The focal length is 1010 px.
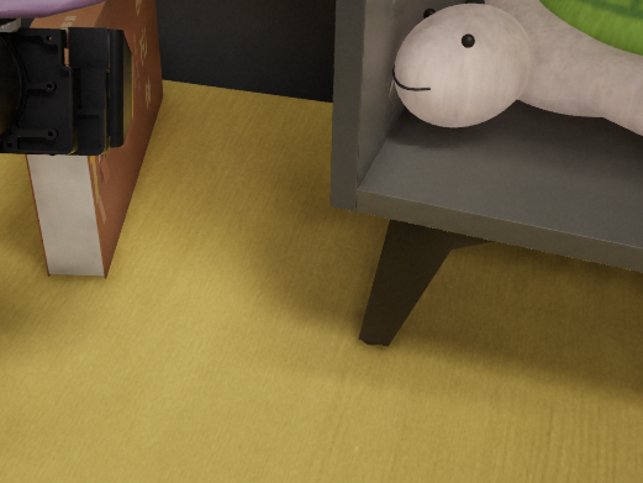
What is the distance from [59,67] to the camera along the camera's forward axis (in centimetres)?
48.9

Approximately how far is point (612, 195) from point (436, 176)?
10.0cm

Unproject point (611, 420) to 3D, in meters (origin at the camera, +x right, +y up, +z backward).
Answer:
(0.179, -0.110, -0.619)

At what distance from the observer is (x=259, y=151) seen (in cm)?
86.3

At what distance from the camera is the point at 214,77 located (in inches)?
40.49

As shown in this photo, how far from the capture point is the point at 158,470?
22.84 inches

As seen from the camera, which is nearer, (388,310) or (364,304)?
(388,310)

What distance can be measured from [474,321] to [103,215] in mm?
267

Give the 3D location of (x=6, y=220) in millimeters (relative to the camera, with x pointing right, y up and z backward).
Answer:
(-241, 16, -775)

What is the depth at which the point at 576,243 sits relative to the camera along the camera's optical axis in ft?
1.793

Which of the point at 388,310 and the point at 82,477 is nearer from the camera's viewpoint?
the point at 82,477

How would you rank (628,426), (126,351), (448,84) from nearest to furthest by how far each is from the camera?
1. (448,84)
2. (628,426)
3. (126,351)

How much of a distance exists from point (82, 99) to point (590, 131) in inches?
12.25

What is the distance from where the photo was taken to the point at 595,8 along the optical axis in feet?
1.998

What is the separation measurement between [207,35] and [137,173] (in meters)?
0.231

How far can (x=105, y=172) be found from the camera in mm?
708

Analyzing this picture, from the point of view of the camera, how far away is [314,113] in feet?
3.008
